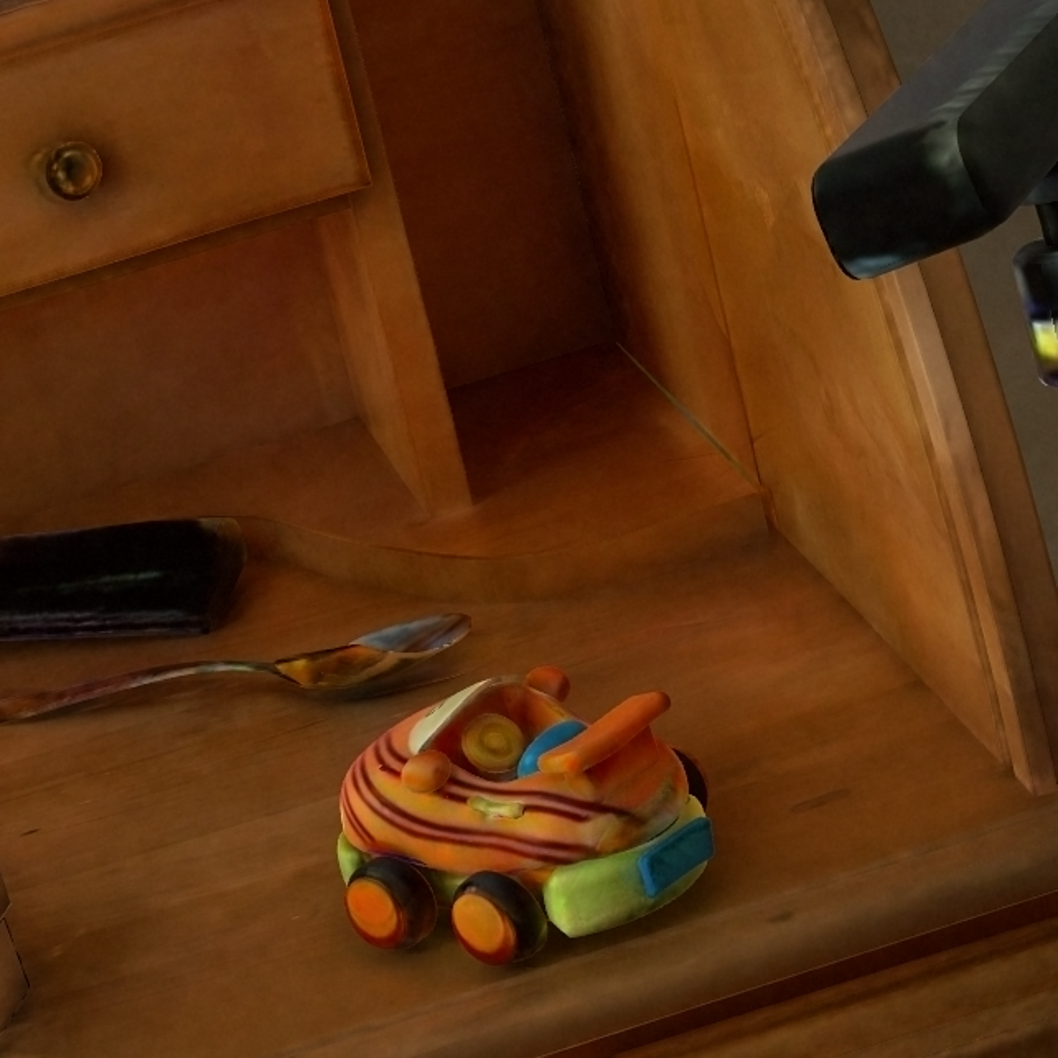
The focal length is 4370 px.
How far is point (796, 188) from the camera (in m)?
1.414
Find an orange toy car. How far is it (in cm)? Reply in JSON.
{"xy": [564, 837], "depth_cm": 130.5}
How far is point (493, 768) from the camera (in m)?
1.347
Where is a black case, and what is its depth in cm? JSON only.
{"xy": [45, 571], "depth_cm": 166.2}
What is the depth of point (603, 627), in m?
1.556
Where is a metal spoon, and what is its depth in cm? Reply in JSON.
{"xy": [351, 661], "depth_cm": 152.9}
